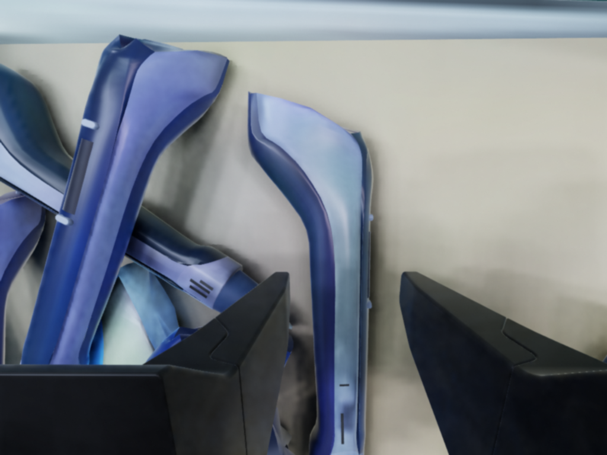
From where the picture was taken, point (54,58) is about 18.5 cm away.
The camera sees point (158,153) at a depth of 14.4 cm.
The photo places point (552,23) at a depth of 14.4 cm.
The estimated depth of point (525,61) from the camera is 14.4 cm.
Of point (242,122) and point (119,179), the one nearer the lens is point (119,179).
